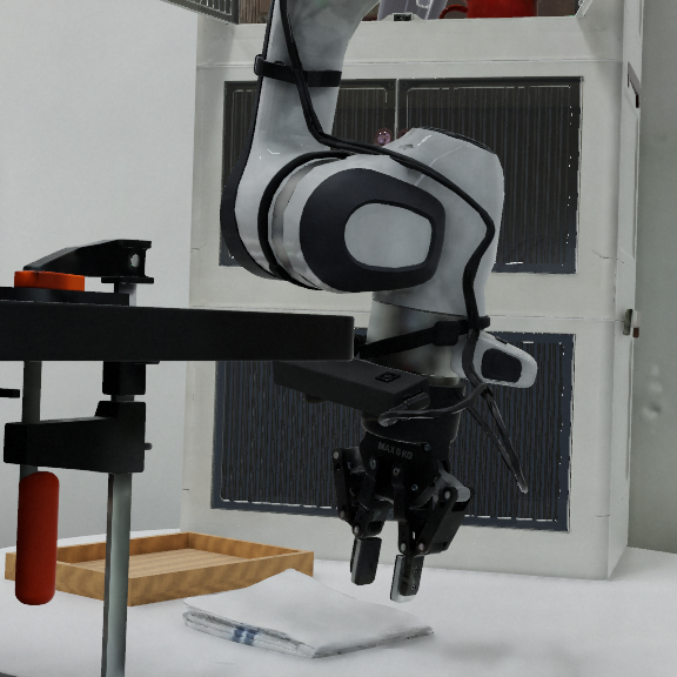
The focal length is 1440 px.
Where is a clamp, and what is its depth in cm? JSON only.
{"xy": [122, 433], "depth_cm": 91.3}
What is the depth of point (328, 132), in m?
1.11
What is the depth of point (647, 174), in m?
1.77
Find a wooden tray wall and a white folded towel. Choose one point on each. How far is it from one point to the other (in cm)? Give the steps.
Wooden tray wall: at (249, 567), depth ≈ 136.9 cm
White folded towel: at (277, 609), depth ≈ 116.2 cm
Difference in the image plane ≈ 3.9 cm
Depth difference = 136.9 − 116.2 = 20.7 cm
Total distance = √(difference in the image plane² + depth difference²) = √(3.9² + 20.7²) = 21.1 cm
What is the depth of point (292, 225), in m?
1.01
